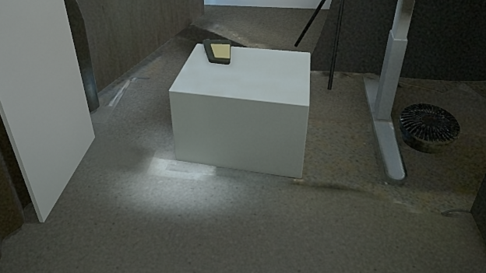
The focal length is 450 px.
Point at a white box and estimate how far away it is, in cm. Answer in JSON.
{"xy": [255, 103], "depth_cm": 142.4}
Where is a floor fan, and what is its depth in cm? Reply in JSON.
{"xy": [429, 124], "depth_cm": 163.2}
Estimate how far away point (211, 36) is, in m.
2.48
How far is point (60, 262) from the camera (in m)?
1.32
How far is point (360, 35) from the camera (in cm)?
198.5
